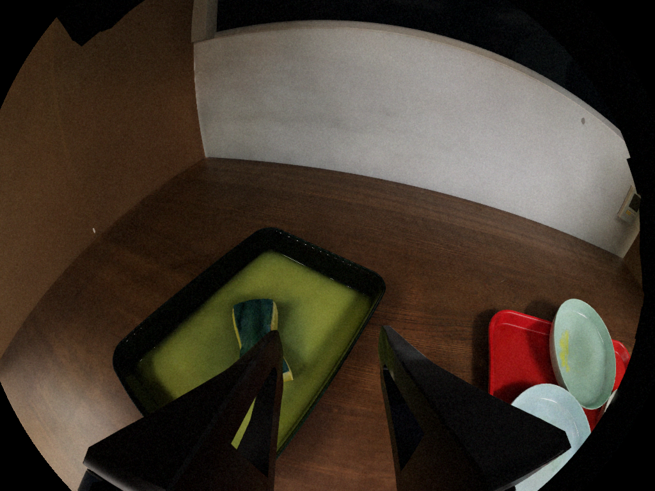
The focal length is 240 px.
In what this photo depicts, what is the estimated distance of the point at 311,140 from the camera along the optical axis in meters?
0.567

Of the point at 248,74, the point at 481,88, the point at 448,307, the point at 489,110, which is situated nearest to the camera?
the point at 448,307

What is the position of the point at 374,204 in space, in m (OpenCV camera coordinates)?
(0.096, -0.084, 0.488)

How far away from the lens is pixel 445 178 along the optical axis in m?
0.543

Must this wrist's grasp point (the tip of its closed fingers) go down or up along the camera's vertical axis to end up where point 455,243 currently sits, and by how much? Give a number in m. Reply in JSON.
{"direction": "up", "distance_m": 0.043}

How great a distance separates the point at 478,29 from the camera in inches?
12.50

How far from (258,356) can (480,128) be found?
0.608 m

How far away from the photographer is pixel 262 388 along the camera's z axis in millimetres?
77

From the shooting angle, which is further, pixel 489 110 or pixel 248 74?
pixel 248 74

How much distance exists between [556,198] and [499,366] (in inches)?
22.47

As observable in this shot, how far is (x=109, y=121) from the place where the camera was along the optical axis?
0.307 metres

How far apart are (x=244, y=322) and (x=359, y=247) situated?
0.709 ft

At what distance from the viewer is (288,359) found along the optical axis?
22.2 cm

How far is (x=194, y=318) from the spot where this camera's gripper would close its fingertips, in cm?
22.0

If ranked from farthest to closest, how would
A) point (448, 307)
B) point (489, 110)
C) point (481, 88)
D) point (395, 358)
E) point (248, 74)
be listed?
point (248, 74), point (489, 110), point (481, 88), point (448, 307), point (395, 358)

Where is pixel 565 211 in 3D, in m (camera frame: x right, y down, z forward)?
(0.702, -0.101, 0.471)

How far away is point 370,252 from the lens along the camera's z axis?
37.3 cm

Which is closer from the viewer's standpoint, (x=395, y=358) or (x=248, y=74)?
(x=395, y=358)

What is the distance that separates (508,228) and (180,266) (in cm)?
67.5

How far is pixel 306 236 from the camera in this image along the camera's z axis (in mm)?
391

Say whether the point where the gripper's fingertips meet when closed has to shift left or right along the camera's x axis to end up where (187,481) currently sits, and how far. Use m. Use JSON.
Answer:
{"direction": "left", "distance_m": 0.024}

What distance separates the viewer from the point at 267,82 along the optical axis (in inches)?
19.26

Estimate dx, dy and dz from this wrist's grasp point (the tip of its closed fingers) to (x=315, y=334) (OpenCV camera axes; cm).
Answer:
(-1.4, 5.4, 15.4)

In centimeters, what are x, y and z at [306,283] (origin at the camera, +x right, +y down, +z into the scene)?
(-2.7, 4.7, 30.1)

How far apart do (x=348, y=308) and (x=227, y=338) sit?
14.0cm

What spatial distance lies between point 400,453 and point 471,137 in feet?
1.972

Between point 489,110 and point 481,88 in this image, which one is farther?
point 489,110
